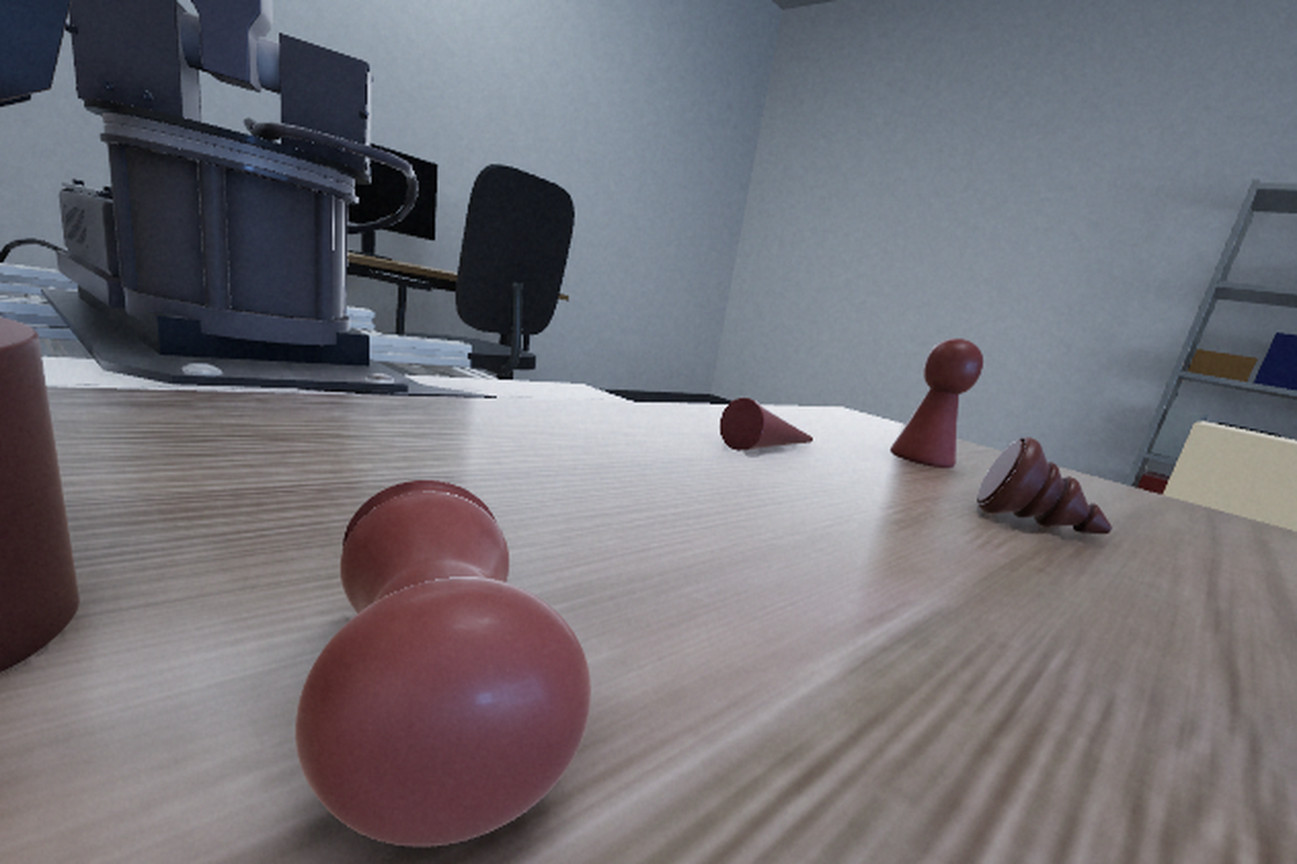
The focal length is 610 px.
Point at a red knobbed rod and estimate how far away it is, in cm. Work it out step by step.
Location: (483, 733)
Endpoints: (330, 639), (588, 709)
Apparent span = √((588 - 330)² + (709 - 639)²) = 267 px
Actual span ≈ 2.5 cm
Depth = focal length × actual span / apparent span = 610 × 2.5 / 267 = 5.7 cm
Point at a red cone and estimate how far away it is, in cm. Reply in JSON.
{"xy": [760, 425], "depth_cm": 28.2}
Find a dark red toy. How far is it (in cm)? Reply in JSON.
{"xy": [1049, 501], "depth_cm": 24.8}
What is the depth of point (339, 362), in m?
0.32
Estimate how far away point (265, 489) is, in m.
0.14
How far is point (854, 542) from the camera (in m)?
0.19
